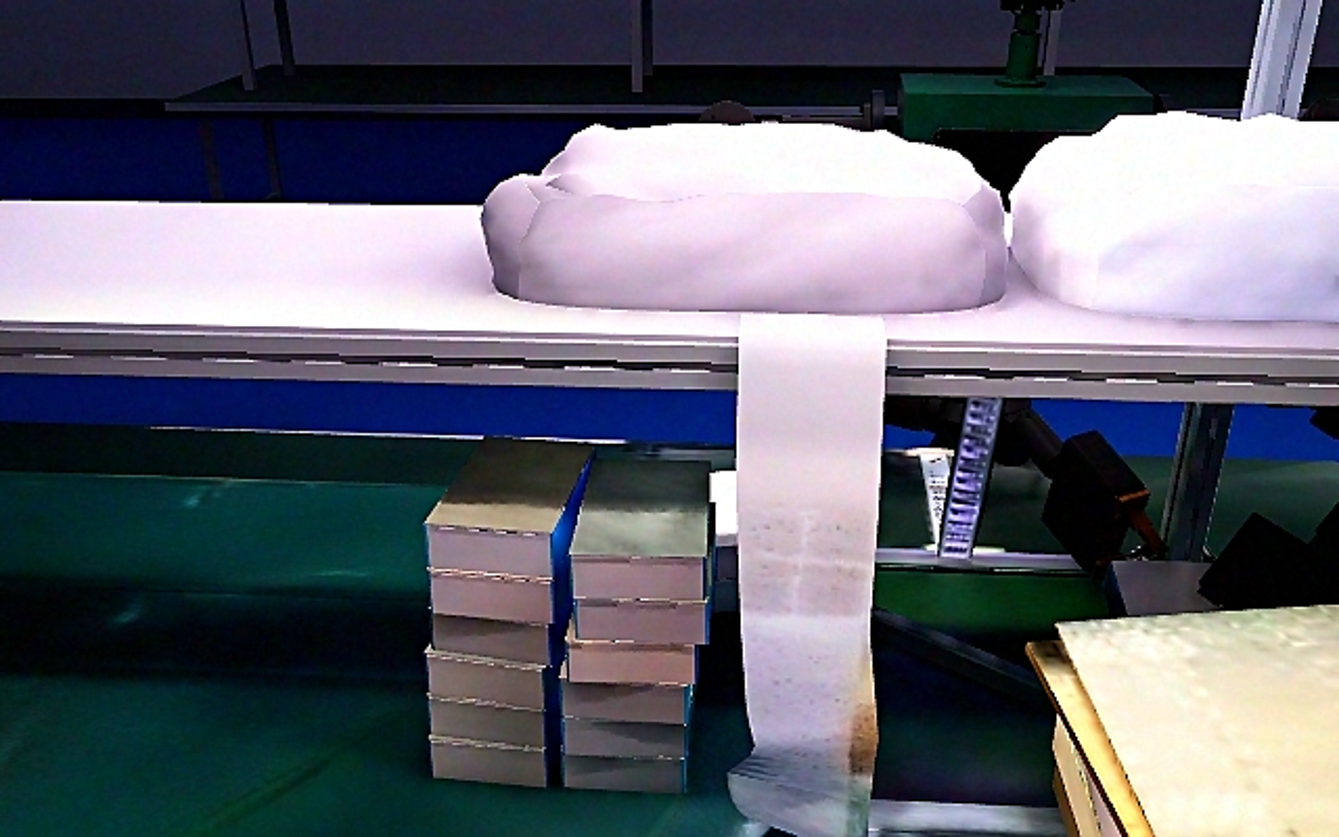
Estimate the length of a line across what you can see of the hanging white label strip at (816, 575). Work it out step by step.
Actual size ≈ 10.1 cm
Edge pixels: (738, 573), (872, 577)
Size in pixels = √((872 - 738)² + (577 - 573)²) = 134 px
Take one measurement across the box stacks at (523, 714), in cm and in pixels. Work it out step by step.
Actual size ≈ 24.0 cm
Edge pixels: (427, 710), (692, 723)
Size in pixels = √((692 - 427)² + (723 - 710)²) = 265 px
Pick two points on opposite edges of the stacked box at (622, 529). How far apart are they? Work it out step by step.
Actual size ≈ 11.1 cm
Edge pixels: (575, 528), (708, 531)
Size in pixels = √((708 - 575)² + (531 - 528)²) = 133 px
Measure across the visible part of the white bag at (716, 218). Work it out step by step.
Actual size ≈ 42.1 cm
Edge pixels: (479, 218), (1003, 218)
Size in pixels = 1003 - 479 = 524 px
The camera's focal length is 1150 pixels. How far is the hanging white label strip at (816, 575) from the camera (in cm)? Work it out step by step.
Distance from the camera = focal length · actual size / size in pixels = 1150 · 10.1 / 134 = 86.7 cm
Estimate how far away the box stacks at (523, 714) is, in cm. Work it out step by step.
Distance from the camera = focal length · actual size / size in pixels = 1150 · 24.0 / 265 = 104.2 cm
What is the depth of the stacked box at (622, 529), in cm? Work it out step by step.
Distance from the camera = focal length · actual size / size in pixels = 1150 · 11.1 / 133 = 96.0 cm
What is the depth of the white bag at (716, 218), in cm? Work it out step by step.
Distance from the camera = focal length · actual size / size in pixels = 1150 · 42.1 / 524 = 92.4 cm
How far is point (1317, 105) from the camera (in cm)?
149.7
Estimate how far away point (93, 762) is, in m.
1.076
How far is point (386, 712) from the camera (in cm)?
113.8
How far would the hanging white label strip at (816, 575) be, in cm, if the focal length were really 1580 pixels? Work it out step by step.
Distance from the camera = focal length · actual size / size in pixels = 1580 · 10.1 / 134 = 119.1 cm
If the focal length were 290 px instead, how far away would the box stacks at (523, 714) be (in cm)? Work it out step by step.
Distance from the camera = focal length · actual size / size in pixels = 290 · 24.0 / 265 = 26.3 cm
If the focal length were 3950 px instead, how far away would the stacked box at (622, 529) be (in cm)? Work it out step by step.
Distance from the camera = focal length · actual size / size in pixels = 3950 · 11.1 / 133 = 329.7 cm
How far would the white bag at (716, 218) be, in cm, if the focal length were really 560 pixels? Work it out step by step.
Distance from the camera = focal length · actual size / size in pixels = 560 · 42.1 / 524 = 45.0 cm
